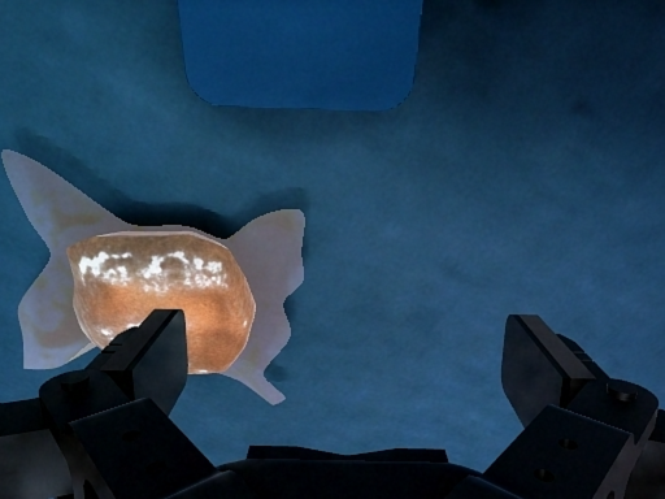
pixel (317,127) z-depth (millimeters):
209
true distance the wrapped orange brown bread located at (98,287) to pixel (204,47) (millimeters):
120
pixel (317,127) distance from pixel (494,228) (millimeters):
85
range pixel (568,108) to pixel (625,267) (millimeters):
81
the wrapped orange brown bread located at (98,287) camera depth (millimeters):
220
pixel (494,228) camera depth (millimeters):
231
camera depth of pixel (29,491) (millimeters):
98
shallower of pixel (204,47) and pixel (568,108):
pixel (204,47)
